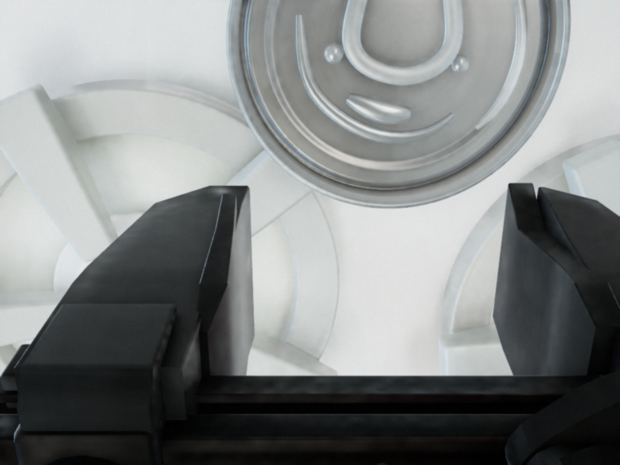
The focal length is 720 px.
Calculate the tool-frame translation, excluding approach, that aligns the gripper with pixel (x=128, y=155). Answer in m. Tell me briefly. Move 0.067 meters left and 0.020 meters down.
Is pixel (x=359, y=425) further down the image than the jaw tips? Yes.
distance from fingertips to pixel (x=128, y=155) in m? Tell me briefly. Distance from the fingertips to pixel (x=128, y=155): 0.135 meters.
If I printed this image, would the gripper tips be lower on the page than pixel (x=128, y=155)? Yes.
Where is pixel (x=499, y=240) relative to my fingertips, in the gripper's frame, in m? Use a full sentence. Move the gripper 0.051 meters right, 0.049 meters down and 0.116 meters forward.
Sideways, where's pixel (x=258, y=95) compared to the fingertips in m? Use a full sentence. Taken left-right from the claw, pixel (x=258, y=95) is located 0.021 meters left.
